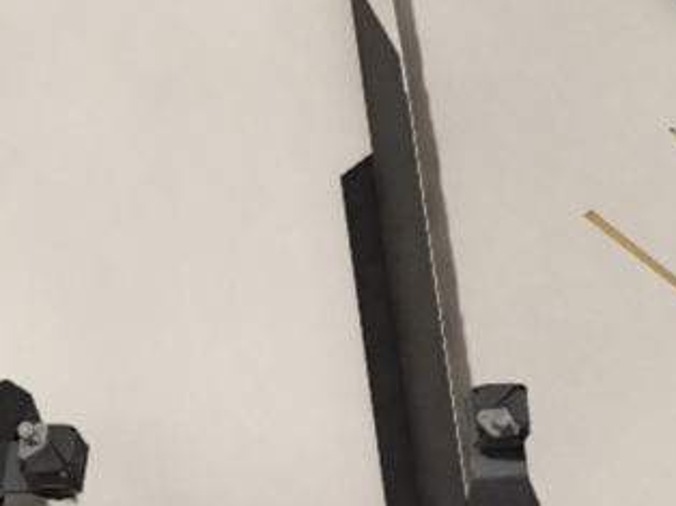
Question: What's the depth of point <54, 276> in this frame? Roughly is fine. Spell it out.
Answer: two hundred forty-seven centimetres

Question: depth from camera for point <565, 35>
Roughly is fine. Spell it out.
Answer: two hundred fifty-six centimetres

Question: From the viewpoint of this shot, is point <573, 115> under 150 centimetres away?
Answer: no

